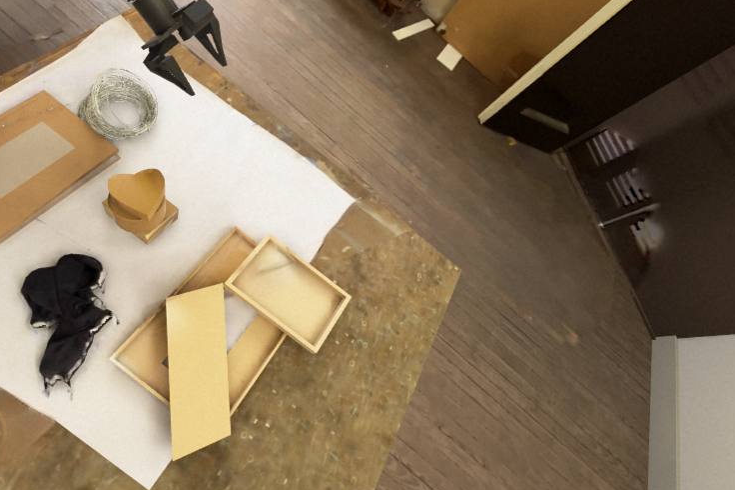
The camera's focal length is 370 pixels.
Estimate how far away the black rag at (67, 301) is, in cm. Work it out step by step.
True size: about 16.4 cm
Endpoints: (57, 259), (82, 363)
Size in pixels = sqrt((82 - 57)^2 + (363 - 259)^2) = 107 px
Distance = focal length * true size / size in pixels = 370 * 16.4 / 107 = 56.7 cm
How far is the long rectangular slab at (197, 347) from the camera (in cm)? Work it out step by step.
True size: about 23.0 cm
Endpoints: (195, 290), (201, 447)
Size in pixels = sqrt((201 - 195)^2 + (447 - 290)^2) = 157 px
Distance = focal length * true size / size in pixels = 370 * 23.0 / 157 = 54.2 cm
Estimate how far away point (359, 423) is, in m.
0.662
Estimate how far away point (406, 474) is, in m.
1.393
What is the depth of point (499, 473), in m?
1.528
